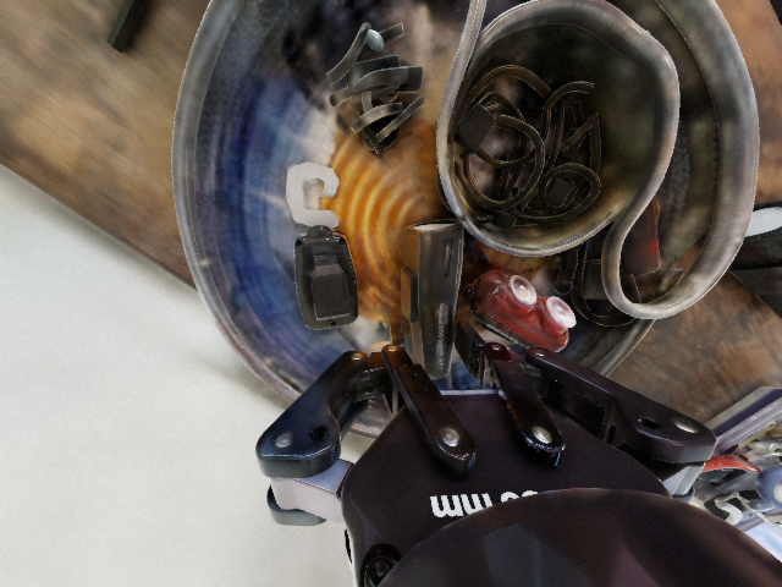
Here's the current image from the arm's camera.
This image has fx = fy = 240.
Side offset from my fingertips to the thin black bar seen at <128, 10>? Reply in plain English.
From here, 16.2 cm left.
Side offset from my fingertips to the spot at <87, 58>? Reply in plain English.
From here, 19.8 cm left.
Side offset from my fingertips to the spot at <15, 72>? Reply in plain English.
From here, 24.3 cm left.
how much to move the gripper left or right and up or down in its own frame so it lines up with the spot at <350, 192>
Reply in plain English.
It's 5.1 cm left and 9.2 cm up in the gripper's frame.
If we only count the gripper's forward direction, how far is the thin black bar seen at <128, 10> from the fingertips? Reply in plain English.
I'd say 1.3 cm.
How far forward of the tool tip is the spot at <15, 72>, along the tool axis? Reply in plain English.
Approximately 2.4 cm.
